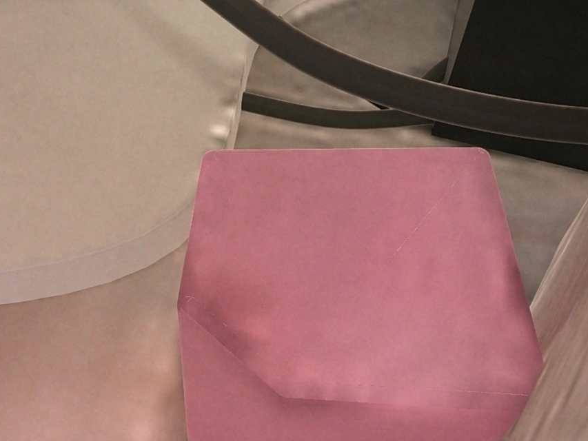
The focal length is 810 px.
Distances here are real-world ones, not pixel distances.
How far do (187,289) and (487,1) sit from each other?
0.156 m

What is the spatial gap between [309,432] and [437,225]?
0.167 ft

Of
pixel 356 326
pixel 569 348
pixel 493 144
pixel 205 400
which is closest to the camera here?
pixel 569 348

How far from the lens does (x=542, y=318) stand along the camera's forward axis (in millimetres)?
207

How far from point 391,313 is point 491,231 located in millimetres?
31

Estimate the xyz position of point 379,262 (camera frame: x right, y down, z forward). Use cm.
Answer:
(1.8, 0.9, 16.6)

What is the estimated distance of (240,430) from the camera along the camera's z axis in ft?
0.584

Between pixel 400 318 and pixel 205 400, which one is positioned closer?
pixel 400 318

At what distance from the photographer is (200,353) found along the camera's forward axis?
0.542 ft

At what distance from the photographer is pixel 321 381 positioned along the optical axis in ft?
0.490

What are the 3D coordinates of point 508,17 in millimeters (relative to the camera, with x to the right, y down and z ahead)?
(70, -66, 263)

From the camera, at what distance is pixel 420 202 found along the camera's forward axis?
176 mm

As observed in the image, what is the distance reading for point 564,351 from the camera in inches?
5.39

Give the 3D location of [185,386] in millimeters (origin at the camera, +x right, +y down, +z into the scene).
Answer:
(-26, 39, 188)

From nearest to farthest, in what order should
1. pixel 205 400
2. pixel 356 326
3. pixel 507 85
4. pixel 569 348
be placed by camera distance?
pixel 569 348 → pixel 356 326 → pixel 205 400 → pixel 507 85

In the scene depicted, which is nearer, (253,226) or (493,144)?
(253,226)

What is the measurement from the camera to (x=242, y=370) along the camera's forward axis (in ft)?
0.503

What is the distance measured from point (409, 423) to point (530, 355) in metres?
0.027

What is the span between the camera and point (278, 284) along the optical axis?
0.161 metres

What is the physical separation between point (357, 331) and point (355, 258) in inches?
0.66

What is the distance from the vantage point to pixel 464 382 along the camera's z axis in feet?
0.497

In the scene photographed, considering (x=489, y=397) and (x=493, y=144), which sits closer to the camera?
(x=489, y=397)
